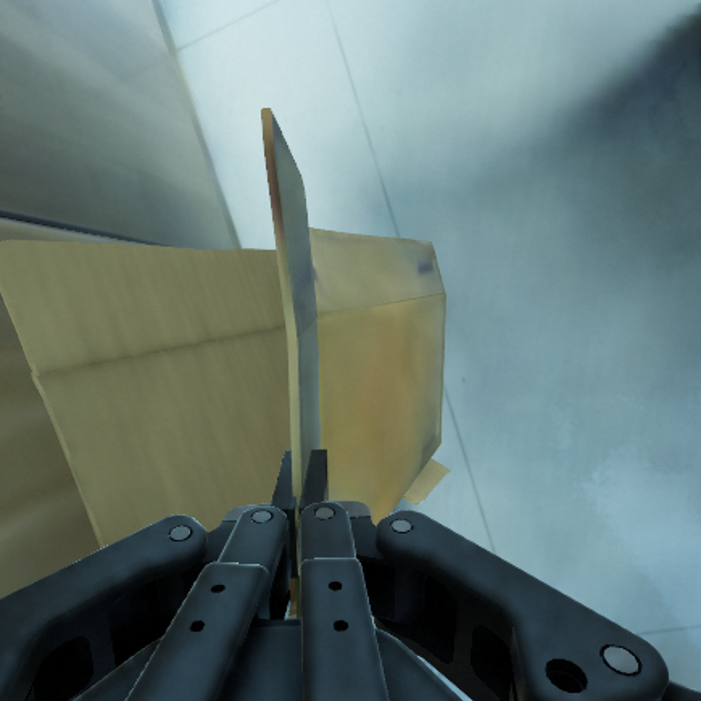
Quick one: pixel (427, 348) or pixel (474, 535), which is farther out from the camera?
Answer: Pixel (474, 535)
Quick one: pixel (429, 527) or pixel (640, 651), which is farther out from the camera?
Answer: Pixel (429, 527)
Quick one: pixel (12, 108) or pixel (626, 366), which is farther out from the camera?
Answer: Pixel (626, 366)
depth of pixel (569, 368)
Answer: Approx. 523 mm
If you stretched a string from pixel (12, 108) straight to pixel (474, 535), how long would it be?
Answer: Approx. 571 mm
